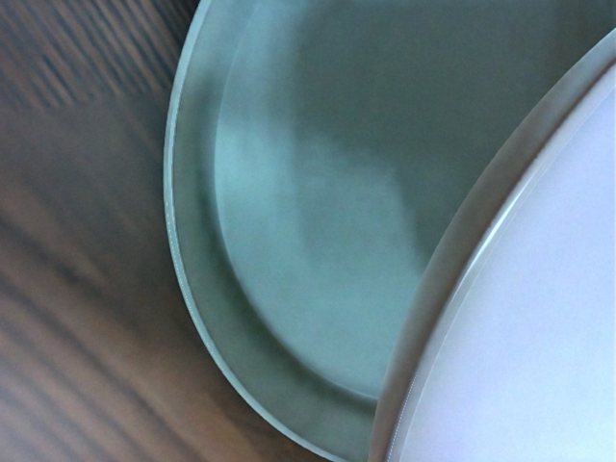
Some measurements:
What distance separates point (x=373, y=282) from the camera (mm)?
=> 177 mm
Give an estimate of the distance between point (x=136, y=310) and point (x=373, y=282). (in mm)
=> 67 mm
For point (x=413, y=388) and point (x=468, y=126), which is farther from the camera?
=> point (x=468, y=126)
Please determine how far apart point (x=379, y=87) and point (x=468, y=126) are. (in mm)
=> 30 mm
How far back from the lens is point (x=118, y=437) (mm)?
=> 172 mm
